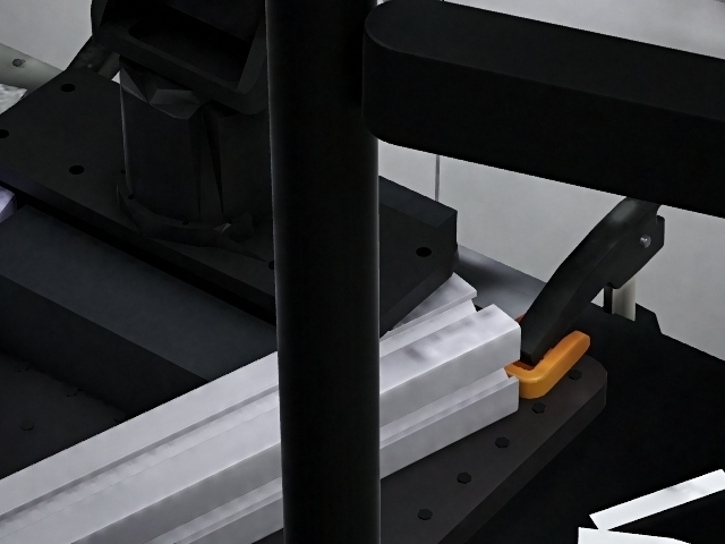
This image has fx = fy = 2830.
Question: How far is the spot at pixel column 639, row 121 from me, looking through this camera?
Answer: 607 mm

Question: If I'm looking through this camera, how far away is the spot at pixel column 212, row 241?
Answer: 1075 mm

Question: Is the distance from the camera to the spot at pixel column 423, row 323 smaller than the distance from the camera to the spot at pixel column 499, row 5? Reply YES or NO.
Answer: YES

Question: The spot at pixel column 606, row 317 closer than 2400 mm to the lens? Reply YES or NO.
Answer: YES

Question: Report the depth value at the spot at pixel column 24, row 203.
Answer: 1131 mm

